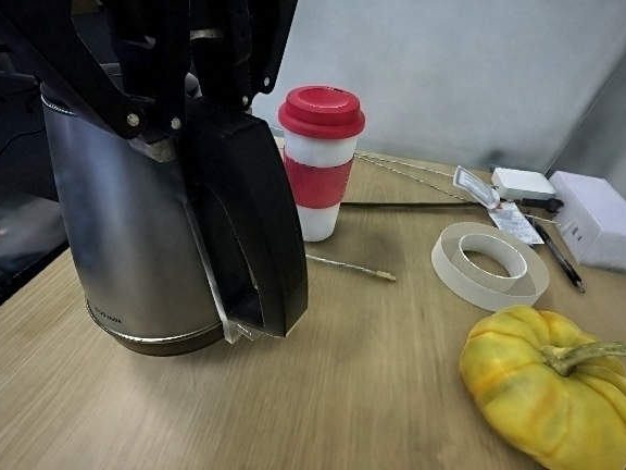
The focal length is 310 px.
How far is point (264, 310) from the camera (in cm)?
18.9
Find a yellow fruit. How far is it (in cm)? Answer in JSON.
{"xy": [581, 384], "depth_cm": 22.8}
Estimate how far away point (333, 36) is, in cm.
55.3
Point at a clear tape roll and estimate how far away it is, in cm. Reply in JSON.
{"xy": [493, 244], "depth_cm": 41.5}
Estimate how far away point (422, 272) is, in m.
0.393
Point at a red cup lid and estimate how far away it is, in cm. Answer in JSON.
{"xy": [320, 114], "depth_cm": 29.6}
